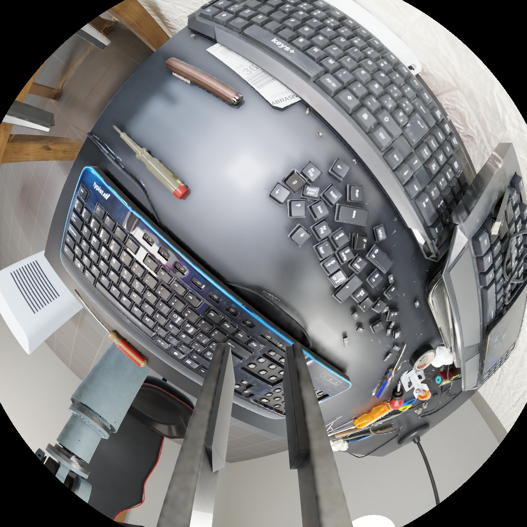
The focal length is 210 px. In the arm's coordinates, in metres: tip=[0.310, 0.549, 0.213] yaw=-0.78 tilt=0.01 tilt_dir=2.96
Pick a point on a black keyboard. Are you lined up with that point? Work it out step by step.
Black keyboard: pixel (367, 117)
Going straight down, the gripper lands at: (262, 273)
Error right in the image ≈ 0.098 m
Error up in the image ≈ 0.163 m
Image right, in the arm's axes = (cos(yaw), sin(yaw)) = (cos(-0.78), sin(-0.78)) = (0.711, -0.703)
Image up, in the arm's axes = (-sin(yaw), cos(yaw)) = (0.703, 0.711)
Move = error right * image right + error up * image up = 0.098 * (0.711, -0.703) + 0.163 * (0.703, 0.711) = (0.184, 0.047) m
New position = tip + move = (0.310, 0.549) + (0.184, 0.047) = (0.494, 0.596) m
Length of the move = sqrt(0.184^2 + 0.047^2) = 0.190 m
Lined up (within 0.02 m)? 0.190 >= 0.02, so no
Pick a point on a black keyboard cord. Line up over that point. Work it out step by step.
Black keyboard cord: pixel (103, 152)
Going straight down, the gripper lands at: (262, 273)
Error right in the image ≈ -0.180 m
Error up in the image ≈ 0.147 m
Image right, in the arm's axes = (cos(yaw), sin(yaw)) = (cos(-0.78), sin(-0.78)) = (0.711, -0.703)
Image up, in the arm's axes = (-sin(yaw), cos(yaw)) = (0.703, 0.711)
Move = error right * image right + error up * image up = -0.180 * (0.711, -0.703) + 0.147 * (0.703, 0.711) = (-0.025, 0.231) m
New position = tip + move = (0.310, 0.549) + (-0.025, 0.231) = (0.285, 0.780) m
Length of the move = sqrt((-0.025)^2 + 0.231^2) = 0.232 m
Lined up before moving (within 0.02 m)? 0.232 >= 0.02, so no
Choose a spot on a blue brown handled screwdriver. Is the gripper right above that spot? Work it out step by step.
Blue brown handled screwdriver: pixel (390, 374)
Going straight down, the gripper lands at: (262, 273)
Error right in the image ≈ 0.210 m
Error up in the image ≈ -0.175 m
Image right, in the arm's axes = (cos(yaw), sin(yaw)) = (cos(-0.78), sin(-0.78)) = (0.711, -0.703)
Image up, in the arm's axes = (-sin(yaw), cos(yaw)) = (0.703, 0.711)
Move = error right * image right + error up * image up = 0.210 * (0.711, -0.703) + (-0.175) * (0.703, 0.711) = (0.026, -0.272) m
New position = tip + move = (0.310, 0.549) + (0.026, -0.272) = (0.336, 0.277) m
Length of the move = sqrt(0.026^2 + (-0.272)^2) = 0.273 m
Lined up (within 0.02 m)? 0.273 >= 0.02, so no
